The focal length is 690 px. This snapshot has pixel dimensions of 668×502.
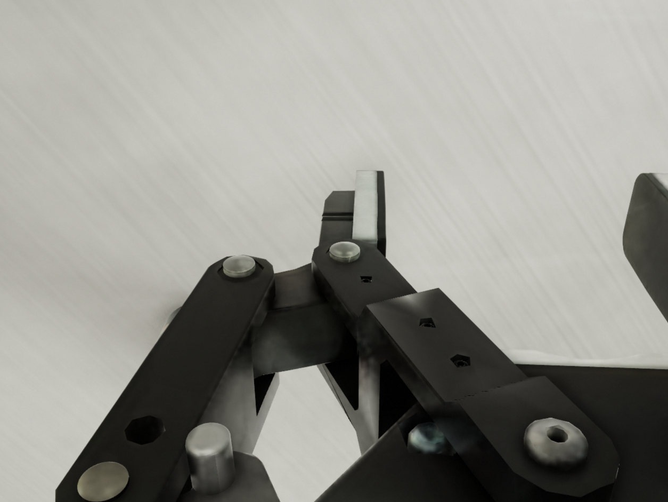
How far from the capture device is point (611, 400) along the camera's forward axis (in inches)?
3.62

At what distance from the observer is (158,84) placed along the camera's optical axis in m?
0.248

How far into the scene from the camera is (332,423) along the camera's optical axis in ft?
1.058

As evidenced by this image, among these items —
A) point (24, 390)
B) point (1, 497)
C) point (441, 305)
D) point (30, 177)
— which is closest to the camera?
point (441, 305)

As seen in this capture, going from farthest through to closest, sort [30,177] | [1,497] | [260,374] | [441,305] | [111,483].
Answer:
[1,497]
[30,177]
[260,374]
[441,305]
[111,483]

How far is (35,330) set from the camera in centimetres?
30.7

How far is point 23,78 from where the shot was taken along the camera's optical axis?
25.0 centimetres

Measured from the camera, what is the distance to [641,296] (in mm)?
277

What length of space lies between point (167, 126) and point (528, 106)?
5.15 inches

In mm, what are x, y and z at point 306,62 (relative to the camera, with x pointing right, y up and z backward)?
(-10, 66, -240)

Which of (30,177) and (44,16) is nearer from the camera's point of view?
(44,16)

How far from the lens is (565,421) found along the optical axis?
76 millimetres

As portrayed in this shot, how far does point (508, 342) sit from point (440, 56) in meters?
0.125

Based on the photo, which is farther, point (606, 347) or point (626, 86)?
point (606, 347)

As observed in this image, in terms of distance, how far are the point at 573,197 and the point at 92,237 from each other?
19.0 cm

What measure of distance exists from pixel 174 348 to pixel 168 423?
15 millimetres

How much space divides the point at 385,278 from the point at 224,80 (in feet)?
0.502

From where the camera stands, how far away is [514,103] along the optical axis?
242mm

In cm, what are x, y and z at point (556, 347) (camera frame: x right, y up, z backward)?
(9.4, -4.1, -29.2)

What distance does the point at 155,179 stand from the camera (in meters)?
0.266

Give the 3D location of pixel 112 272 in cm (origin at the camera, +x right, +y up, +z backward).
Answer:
(-9.3, -0.9, -28.9)

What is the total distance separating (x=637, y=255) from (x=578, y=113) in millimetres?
99
